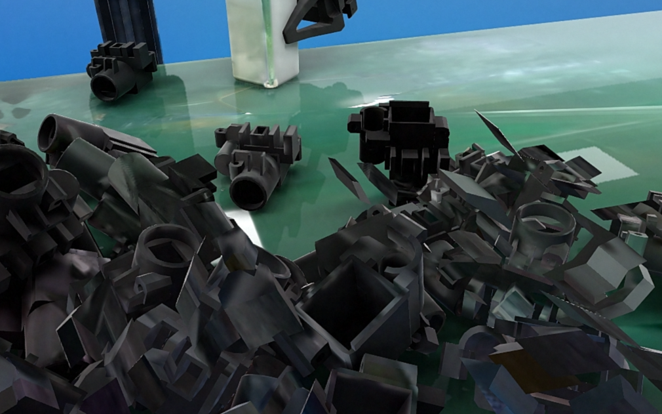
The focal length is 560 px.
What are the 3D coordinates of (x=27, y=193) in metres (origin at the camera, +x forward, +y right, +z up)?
(0.222, -0.121, 0.005)

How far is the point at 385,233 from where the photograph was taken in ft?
0.764

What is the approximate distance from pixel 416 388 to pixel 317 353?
0.034 m

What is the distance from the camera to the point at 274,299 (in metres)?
0.187

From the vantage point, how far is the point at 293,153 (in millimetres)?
396

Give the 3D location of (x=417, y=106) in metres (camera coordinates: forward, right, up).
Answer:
(0.369, 0.057, 0.066)

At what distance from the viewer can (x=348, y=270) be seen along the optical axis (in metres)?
0.203

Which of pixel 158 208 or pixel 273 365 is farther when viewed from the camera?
pixel 158 208

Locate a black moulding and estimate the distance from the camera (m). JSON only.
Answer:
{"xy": [262, 153], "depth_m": 0.373}

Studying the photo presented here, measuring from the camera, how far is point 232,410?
0.569ft

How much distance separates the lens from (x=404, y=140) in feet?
1.167

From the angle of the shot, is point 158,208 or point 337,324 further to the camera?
point 158,208

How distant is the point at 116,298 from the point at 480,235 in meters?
0.185

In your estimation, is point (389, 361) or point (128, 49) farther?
point (128, 49)

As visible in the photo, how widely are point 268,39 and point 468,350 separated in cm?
41.1

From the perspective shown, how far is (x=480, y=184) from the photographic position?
31.5cm

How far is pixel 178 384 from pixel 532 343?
0.396 ft

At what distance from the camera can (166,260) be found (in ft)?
0.793
